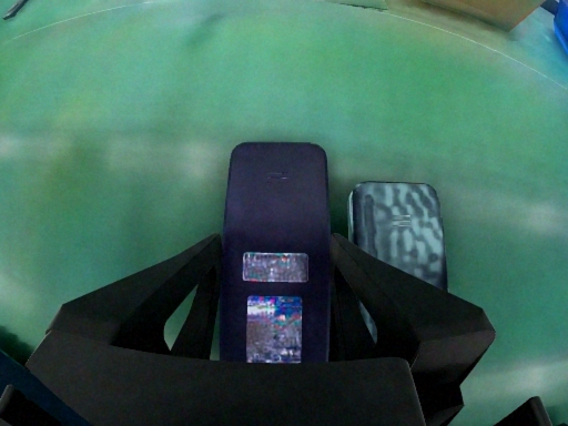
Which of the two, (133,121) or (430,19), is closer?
(133,121)

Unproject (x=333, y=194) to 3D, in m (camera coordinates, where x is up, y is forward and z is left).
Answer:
(0.009, 0.145, -0.025)

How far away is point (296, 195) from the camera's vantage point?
0.419 ft

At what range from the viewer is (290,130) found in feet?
0.509

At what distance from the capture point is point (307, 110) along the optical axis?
0.159 meters

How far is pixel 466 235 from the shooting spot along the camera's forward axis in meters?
0.138

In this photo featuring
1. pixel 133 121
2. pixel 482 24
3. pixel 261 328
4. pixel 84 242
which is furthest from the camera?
pixel 482 24

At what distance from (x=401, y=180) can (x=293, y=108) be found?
0.242 ft

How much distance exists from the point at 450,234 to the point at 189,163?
0.490ft

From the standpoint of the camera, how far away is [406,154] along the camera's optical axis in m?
0.151

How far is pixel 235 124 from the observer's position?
157mm

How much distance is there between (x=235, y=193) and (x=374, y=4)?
21.9 cm

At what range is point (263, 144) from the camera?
0.135m

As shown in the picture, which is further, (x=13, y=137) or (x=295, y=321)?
(x=13, y=137)

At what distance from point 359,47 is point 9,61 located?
39.0cm

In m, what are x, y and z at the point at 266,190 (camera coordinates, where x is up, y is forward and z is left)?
(0.010, 0.128, 0.008)

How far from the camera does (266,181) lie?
0.425 feet

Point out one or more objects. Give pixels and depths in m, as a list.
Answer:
- dark back cover (291, 206): 0.126 m
